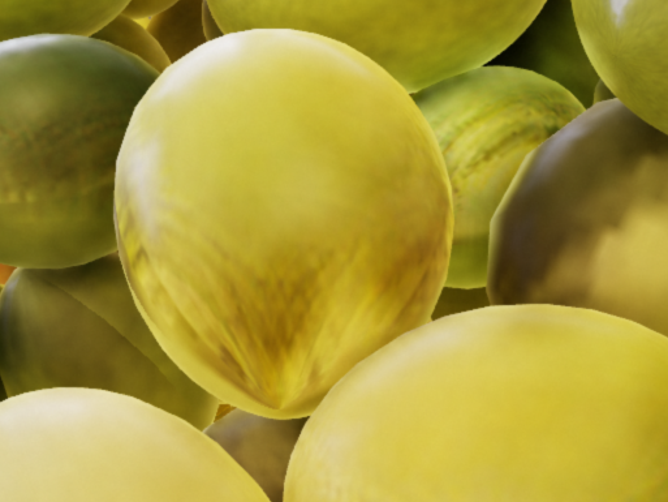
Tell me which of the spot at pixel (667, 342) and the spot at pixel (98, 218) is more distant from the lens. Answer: The spot at pixel (98, 218)
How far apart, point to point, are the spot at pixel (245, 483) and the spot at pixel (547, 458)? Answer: Approximately 4.1 centimeters
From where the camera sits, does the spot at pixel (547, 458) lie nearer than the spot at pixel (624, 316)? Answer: Yes
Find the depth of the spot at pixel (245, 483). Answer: Approximately 12.8 centimeters
